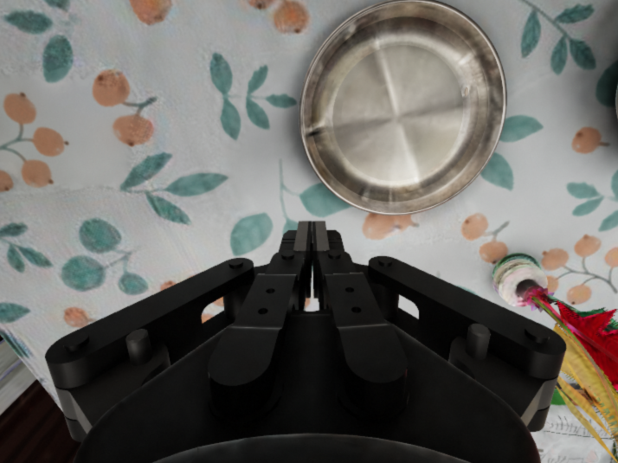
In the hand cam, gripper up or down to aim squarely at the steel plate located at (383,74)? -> Up.
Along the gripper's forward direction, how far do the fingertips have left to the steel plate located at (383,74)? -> Roughly 8.3 centimeters.
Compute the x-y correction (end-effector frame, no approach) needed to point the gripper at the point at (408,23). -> Right by 6.2 centimeters, up by 11.6 centimeters.
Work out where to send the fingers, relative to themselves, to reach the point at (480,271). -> Right by 13.9 centimeters, down by 6.6 centimeters, forward by 8.5 centimeters.
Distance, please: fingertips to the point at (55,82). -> Roughly 20.7 centimeters.
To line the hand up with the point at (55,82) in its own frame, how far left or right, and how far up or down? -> Left by 17.2 centimeters, up by 8.1 centimeters.
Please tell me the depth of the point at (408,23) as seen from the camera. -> Roughly 19.9 centimeters.
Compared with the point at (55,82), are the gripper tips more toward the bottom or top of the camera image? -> Bottom.
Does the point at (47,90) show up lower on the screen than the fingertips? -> No.
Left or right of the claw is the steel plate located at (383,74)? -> Right.
